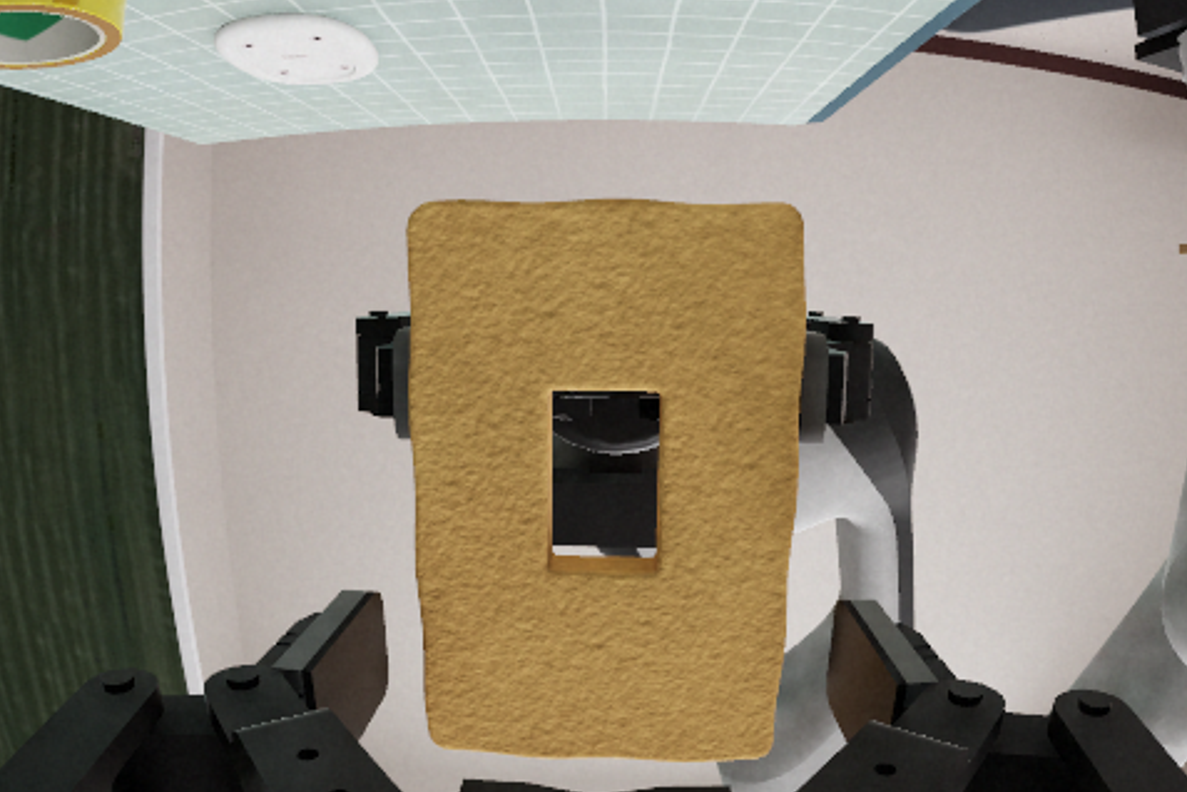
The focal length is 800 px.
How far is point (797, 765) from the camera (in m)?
0.452
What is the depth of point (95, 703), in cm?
9.0
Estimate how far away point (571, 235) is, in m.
0.141
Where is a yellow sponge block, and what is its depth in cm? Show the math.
Position in the image: (618, 683)
Opposite edges: (413, 480), (798, 480)
Size in pixels = 798 - 413 = 385 px
Real size ≈ 7.2 cm
Distance from the camera = focal length * real size / size in pixels = 800 * 7.2 / 385 = 15.0 cm
